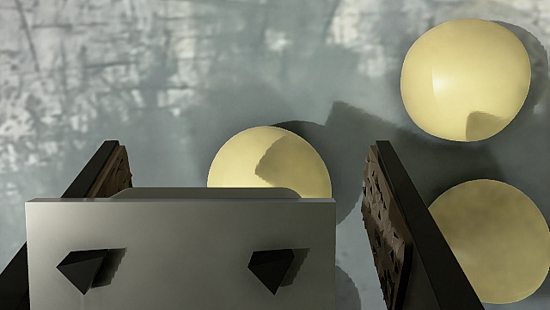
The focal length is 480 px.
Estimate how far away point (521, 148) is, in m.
0.244
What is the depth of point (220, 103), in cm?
24.5
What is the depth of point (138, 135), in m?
0.246
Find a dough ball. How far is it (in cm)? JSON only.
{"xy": [453, 58], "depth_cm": 20.7}
